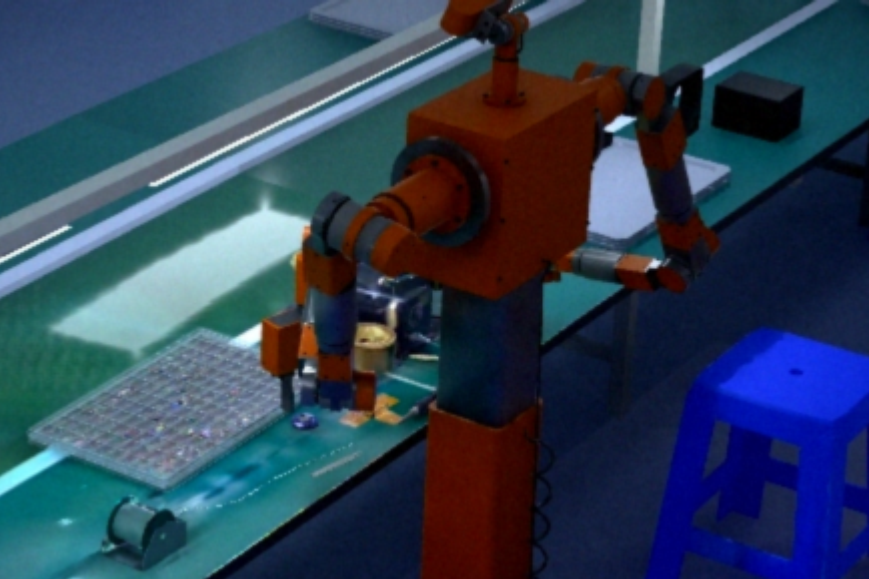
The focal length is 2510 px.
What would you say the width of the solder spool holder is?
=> Just about 0.11 meters.
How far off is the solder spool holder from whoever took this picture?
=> It's about 3.84 meters away.
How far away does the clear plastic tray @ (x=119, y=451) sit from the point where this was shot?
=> Its depth is about 4.07 meters.
